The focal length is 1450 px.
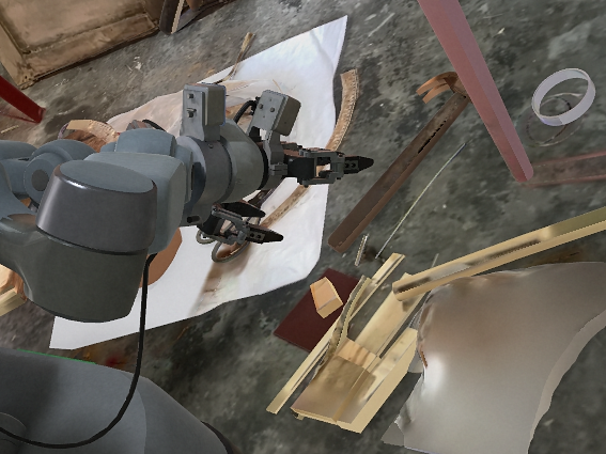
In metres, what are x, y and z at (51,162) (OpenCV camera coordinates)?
(-0.297, -0.076, 1.715)

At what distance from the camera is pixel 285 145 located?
1.656 m

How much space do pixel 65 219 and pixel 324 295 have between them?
33.07 inches

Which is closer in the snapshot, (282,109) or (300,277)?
(282,109)

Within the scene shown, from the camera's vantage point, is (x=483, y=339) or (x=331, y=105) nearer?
(x=483, y=339)

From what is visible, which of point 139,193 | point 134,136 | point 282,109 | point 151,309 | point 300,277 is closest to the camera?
point 139,193

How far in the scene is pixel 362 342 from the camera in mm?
1839

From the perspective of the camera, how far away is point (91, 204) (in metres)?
1.099

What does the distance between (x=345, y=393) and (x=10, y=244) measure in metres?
0.710

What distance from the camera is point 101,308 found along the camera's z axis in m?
1.120

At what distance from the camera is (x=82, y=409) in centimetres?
164.4

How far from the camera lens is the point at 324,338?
188.0cm

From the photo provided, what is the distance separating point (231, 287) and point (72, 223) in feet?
3.155

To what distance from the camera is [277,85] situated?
7.424ft

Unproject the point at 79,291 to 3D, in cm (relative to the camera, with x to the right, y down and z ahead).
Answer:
(-17.1, 4.9, 111.0)

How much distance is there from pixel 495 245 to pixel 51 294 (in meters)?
0.792

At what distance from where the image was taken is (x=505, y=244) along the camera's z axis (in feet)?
5.803

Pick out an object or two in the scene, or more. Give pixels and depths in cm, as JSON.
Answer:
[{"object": "long narrow wooden strip", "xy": [526, 244], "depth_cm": 175.3}, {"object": "pale tan wood block", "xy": [327, 298], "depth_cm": 190.4}, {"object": "white tape roll", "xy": [542, 89], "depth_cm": 192.7}, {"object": "large curved sheet", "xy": [522, 340], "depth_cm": 166.0}]
